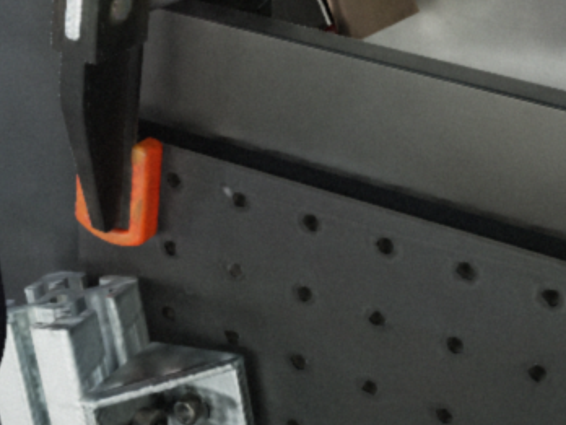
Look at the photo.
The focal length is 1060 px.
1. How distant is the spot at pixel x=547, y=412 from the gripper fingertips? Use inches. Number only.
9.6
